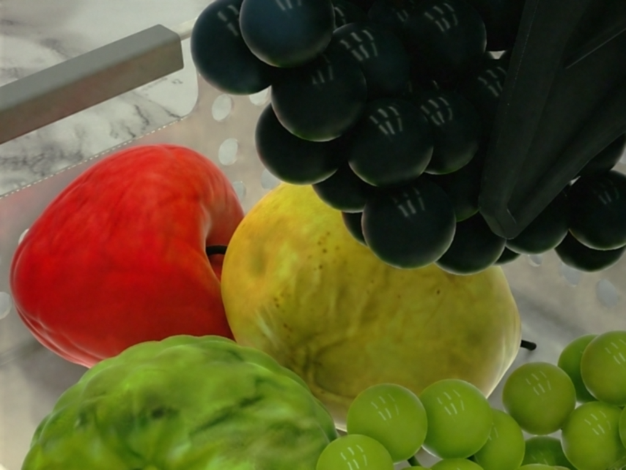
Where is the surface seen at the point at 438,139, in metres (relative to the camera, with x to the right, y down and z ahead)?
(0.024, -0.018, 0.314)

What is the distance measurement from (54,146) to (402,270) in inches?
9.37

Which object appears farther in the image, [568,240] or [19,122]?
[19,122]

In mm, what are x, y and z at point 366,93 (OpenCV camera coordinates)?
(10, -26, 300)

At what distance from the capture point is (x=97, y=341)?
439 mm

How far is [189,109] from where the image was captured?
627mm

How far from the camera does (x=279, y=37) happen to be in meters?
0.282

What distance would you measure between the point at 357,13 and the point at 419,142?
4.1cm

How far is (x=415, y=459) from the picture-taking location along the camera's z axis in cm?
36.2

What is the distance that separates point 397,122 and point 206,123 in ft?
0.699

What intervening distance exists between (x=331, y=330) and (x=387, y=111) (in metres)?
0.114

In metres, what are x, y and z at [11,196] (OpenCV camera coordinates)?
(-0.087, -0.011, 0.473)

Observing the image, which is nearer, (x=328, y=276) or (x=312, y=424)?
(x=312, y=424)

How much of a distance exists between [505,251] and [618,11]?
2.55 inches

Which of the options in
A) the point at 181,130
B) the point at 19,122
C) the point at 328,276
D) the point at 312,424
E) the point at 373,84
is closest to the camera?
the point at 373,84

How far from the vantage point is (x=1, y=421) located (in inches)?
18.46

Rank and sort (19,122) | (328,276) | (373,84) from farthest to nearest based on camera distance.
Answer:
(19,122)
(328,276)
(373,84)

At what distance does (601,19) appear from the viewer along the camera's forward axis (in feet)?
1.080

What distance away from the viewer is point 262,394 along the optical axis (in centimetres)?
36.4

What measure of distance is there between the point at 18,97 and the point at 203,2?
10.00 inches

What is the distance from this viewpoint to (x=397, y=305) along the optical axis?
407 mm

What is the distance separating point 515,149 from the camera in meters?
0.322

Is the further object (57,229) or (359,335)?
(57,229)
